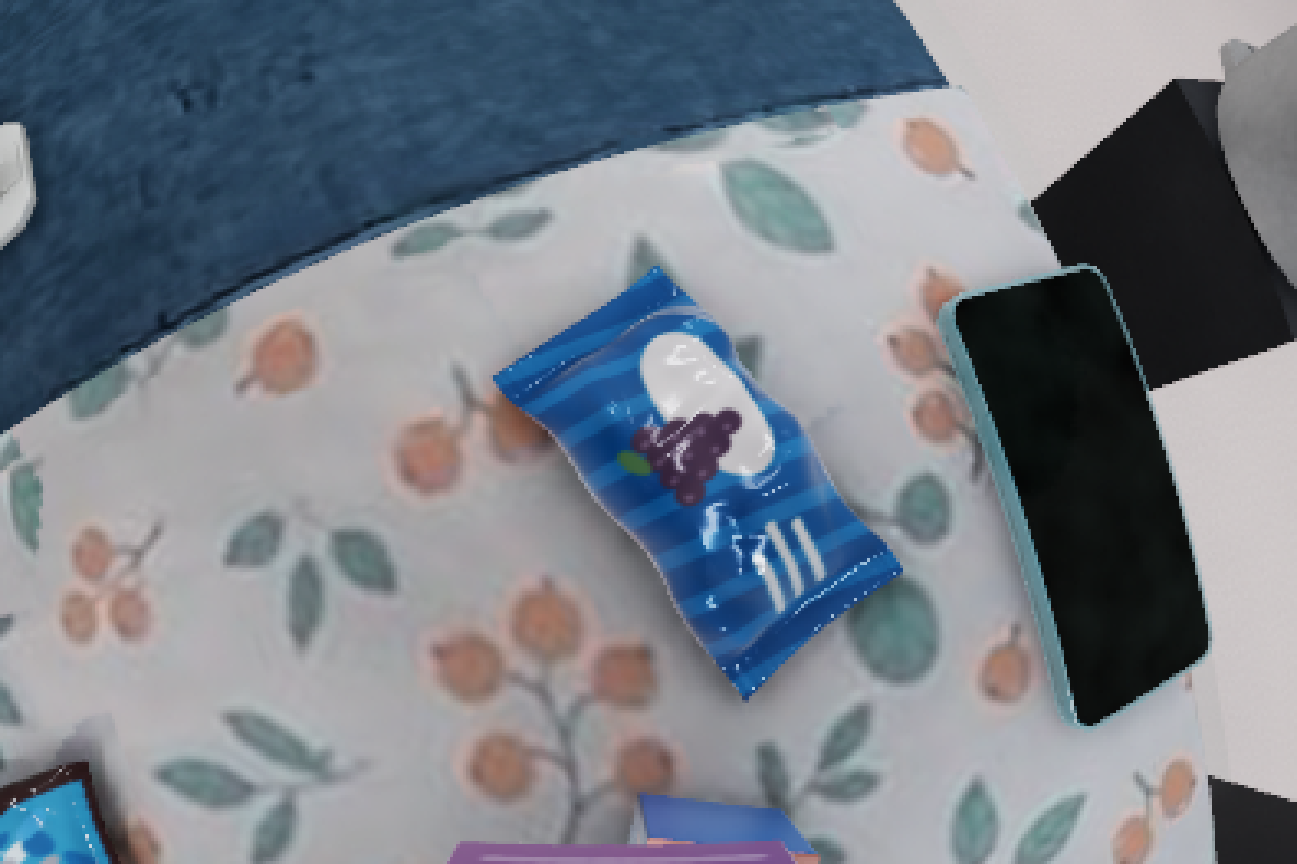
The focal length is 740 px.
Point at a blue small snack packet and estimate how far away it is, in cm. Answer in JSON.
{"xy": [687, 425], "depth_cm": 18.6}
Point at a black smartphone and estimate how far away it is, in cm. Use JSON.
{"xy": [1127, 523], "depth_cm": 21.3}
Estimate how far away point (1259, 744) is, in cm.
99.5
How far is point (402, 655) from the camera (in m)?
0.21
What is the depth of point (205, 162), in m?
0.22
